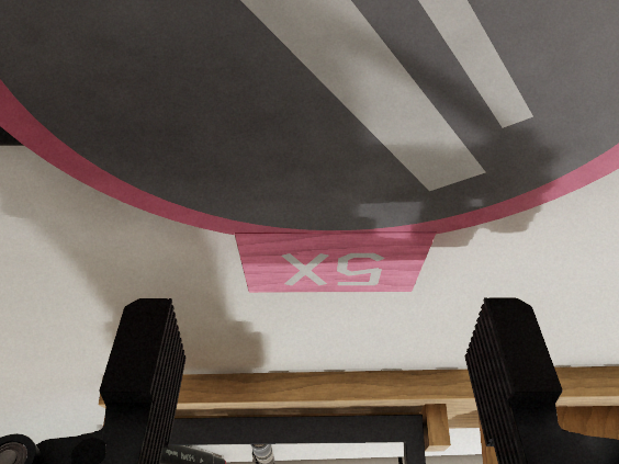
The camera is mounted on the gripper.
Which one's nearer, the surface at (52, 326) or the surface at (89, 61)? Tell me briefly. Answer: the surface at (89, 61)
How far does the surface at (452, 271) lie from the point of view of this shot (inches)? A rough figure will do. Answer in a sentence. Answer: It's about 5 inches away.
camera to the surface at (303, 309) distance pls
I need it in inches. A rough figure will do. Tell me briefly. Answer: About 6 inches.
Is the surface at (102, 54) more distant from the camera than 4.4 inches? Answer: no
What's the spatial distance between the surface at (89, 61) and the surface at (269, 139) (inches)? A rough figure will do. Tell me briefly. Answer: About 1 inch, straight-line.
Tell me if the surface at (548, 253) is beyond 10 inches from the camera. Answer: no
